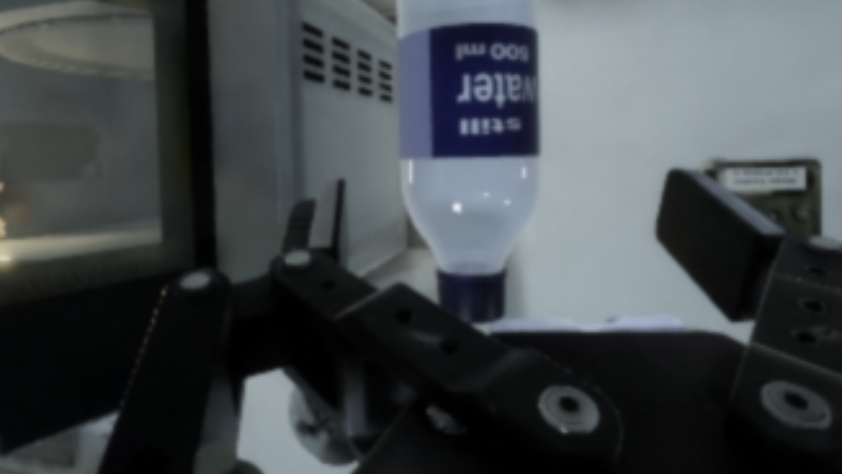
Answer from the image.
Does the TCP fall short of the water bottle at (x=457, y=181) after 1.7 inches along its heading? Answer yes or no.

Yes

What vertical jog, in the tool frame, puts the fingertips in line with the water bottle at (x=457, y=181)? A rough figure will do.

Down by 1 inch

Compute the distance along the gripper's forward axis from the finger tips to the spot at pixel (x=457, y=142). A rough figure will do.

2 inches

